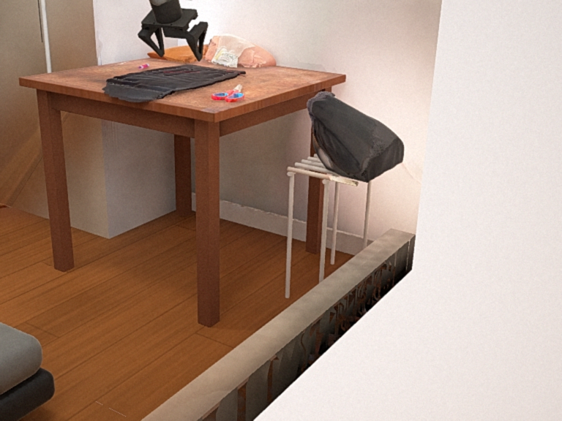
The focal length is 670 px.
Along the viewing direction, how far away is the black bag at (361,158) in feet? 5.4 ft
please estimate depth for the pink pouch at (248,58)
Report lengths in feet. 6.8 ft
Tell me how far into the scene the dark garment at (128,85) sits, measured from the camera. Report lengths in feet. 5.7 ft
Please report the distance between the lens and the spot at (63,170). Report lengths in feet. 6.3 ft
